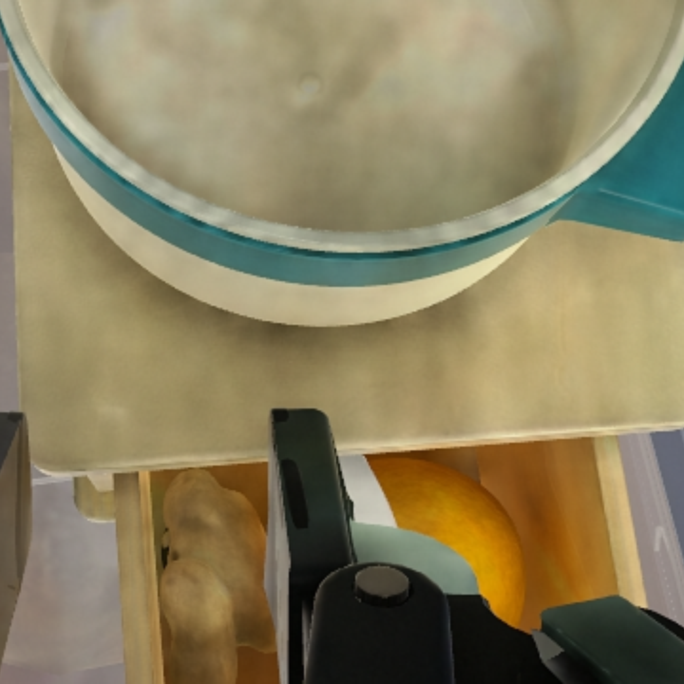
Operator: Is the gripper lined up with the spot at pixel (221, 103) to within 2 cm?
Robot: No
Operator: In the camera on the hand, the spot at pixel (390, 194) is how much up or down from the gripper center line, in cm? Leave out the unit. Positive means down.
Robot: -1.4
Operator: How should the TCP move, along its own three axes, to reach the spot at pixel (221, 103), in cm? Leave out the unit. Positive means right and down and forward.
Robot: (1.2, -3.2, 11.0)
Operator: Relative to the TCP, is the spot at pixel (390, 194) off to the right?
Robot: Yes
